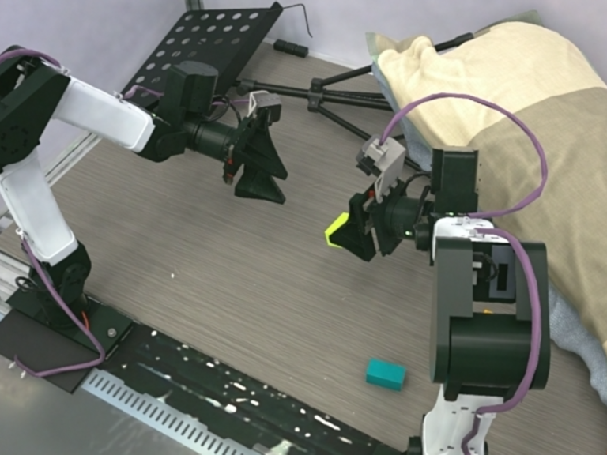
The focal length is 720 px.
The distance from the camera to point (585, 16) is 1.2 m.
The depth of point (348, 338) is 1.1 m.
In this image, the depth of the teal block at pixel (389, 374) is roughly 1.0 m.
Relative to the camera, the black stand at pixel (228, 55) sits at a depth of 1.4 m.
